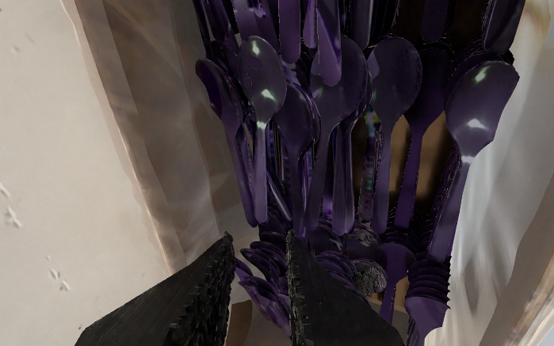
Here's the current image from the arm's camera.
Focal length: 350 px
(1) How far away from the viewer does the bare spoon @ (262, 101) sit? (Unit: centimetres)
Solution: About 21.6 cm.
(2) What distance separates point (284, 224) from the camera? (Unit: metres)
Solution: About 0.318 m.
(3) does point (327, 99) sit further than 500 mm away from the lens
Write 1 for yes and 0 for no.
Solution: 0
